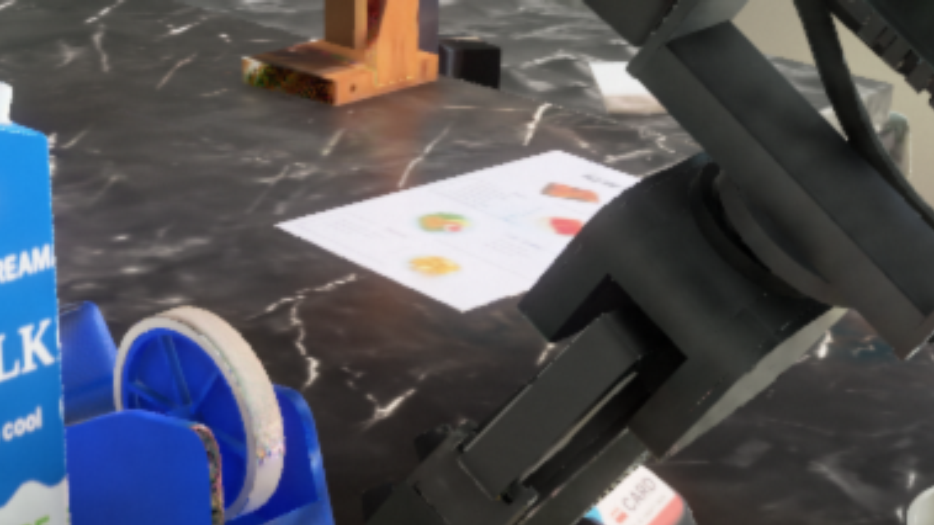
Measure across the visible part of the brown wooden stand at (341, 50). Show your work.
True size: about 16.3 cm
Edges: (243, 75), (418, 31)
Size in the image = sqrt((418 - 243)^2 + (75 - 31)^2) = 180 px
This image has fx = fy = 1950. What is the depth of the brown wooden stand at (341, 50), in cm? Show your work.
Distance = focal length * true size / size in the image = 1950 * 16.3 / 180 = 176.6 cm
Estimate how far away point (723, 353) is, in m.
0.465
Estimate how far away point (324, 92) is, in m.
1.719
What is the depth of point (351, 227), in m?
1.434
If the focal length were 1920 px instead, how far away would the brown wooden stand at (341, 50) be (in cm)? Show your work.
Distance = focal length * true size / size in the image = 1920 * 16.3 / 180 = 173.9 cm
